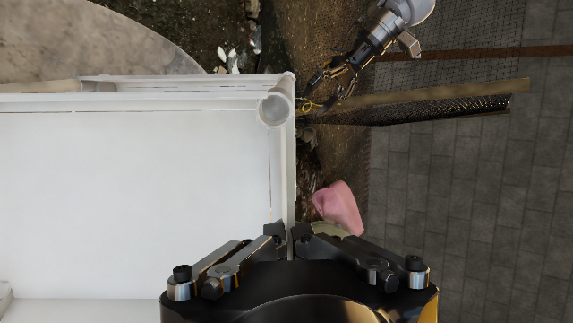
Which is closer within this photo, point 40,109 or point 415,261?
point 415,261

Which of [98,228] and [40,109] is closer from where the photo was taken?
[40,109]

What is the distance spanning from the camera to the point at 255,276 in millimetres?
127

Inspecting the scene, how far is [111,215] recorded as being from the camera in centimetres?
26.6

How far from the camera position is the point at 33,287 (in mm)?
285

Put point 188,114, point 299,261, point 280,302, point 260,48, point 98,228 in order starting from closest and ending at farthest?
point 280,302 → point 299,261 → point 188,114 → point 98,228 → point 260,48

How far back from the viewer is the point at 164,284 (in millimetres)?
281

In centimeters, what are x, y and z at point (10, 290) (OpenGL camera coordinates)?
(-22.3, -10.4, -28.5)

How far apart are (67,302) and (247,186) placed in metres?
0.179

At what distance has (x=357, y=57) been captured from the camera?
73.7 centimetres

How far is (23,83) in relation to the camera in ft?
1.104

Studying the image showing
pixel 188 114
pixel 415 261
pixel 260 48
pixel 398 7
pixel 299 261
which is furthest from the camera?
pixel 260 48

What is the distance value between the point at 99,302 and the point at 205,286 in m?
0.225

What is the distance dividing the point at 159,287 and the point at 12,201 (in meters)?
0.127

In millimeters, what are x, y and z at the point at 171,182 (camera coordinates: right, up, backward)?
(-84, -15, -257)

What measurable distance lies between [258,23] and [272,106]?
172.3 centimetres

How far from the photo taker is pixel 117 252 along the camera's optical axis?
0.900 ft

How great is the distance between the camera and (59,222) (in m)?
0.269

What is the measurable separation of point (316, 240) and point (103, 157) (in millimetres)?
182

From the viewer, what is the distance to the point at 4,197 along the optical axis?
0.867 feet

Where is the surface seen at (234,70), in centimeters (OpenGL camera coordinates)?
(-24.9, 43.2, -167.4)

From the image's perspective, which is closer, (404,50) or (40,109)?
(40,109)

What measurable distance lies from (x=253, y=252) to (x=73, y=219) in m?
0.199
